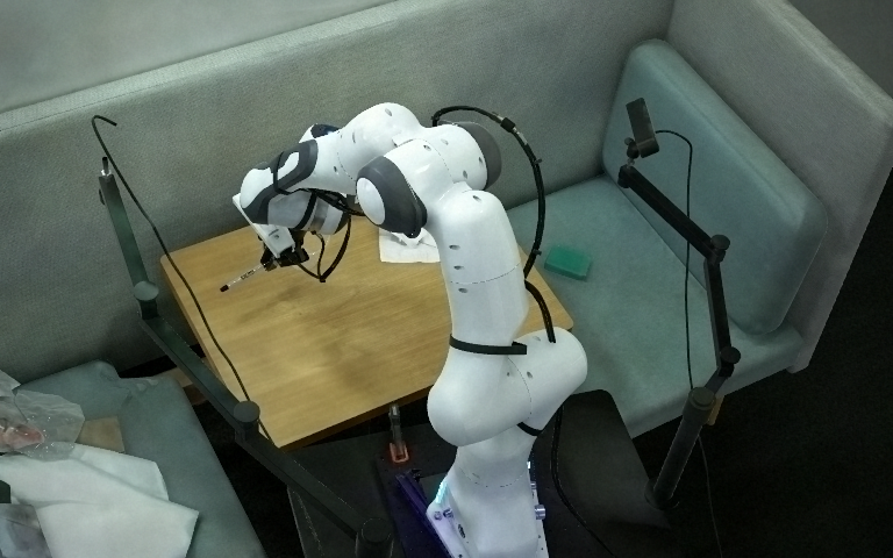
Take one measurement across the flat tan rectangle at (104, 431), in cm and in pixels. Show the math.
Physical size: about 8.0 cm
Opposite edges: (81, 426), (122, 435)
Apparent size = sqrt((122 - 81)^2 + (435 - 426)^2) = 42 px
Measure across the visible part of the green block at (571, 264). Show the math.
Physical size: about 9.2 cm
Opposite edges: (547, 256), (587, 269)
Apparent size = sqrt((587 - 547)^2 + (269 - 256)^2) = 42 px
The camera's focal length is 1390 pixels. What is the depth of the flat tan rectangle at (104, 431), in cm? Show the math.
Distance from the camera = focal length * physical size / apparent size = 1390 * 8.0 / 42 = 264.8 cm
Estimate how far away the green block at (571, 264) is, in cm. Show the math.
Distance from the camera = focal length * physical size / apparent size = 1390 * 9.2 / 42 = 304.5 cm
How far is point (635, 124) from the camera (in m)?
2.343
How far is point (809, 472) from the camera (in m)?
3.369
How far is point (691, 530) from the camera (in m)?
3.237
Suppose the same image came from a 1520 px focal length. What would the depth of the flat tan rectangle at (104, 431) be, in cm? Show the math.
Distance from the camera = focal length * physical size / apparent size = 1520 * 8.0 / 42 = 289.5 cm
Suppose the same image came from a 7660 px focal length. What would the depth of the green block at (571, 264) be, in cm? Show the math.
Distance from the camera = focal length * physical size / apparent size = 7660 * 9.2 / 42 = 1677.9 cm
